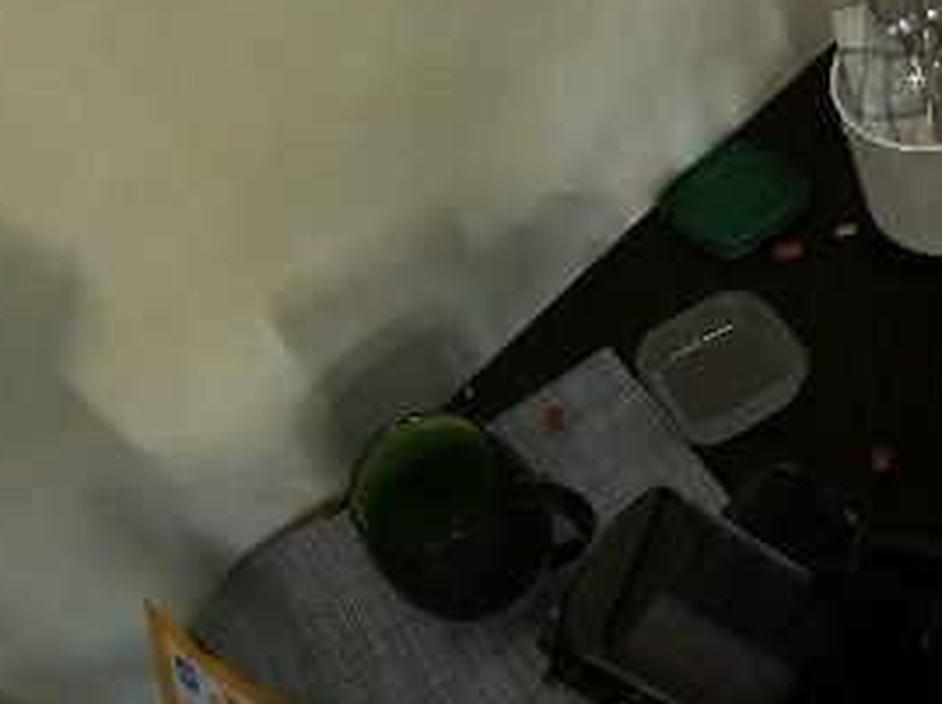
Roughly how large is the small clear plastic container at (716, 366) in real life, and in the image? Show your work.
Physical size ≈ 9.2 cm
Opposite edges: (654, 406), (787, 326)
Apparent size = √((787 − 654)² + (406 − 326)²) = 155 px
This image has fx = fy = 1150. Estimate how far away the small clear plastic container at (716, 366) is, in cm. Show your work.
Distance from the camera = focal length × physical size / apparent size = 1150 × 9.2 / 155 = 68.3 cm
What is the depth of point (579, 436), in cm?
71.9
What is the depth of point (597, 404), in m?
0.728
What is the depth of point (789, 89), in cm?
84.6
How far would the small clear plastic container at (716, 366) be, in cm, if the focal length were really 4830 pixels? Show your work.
Distance from the camera = focal length × physical size / apparent size = 4830 × 9.2 / 155 = 286.7 cm
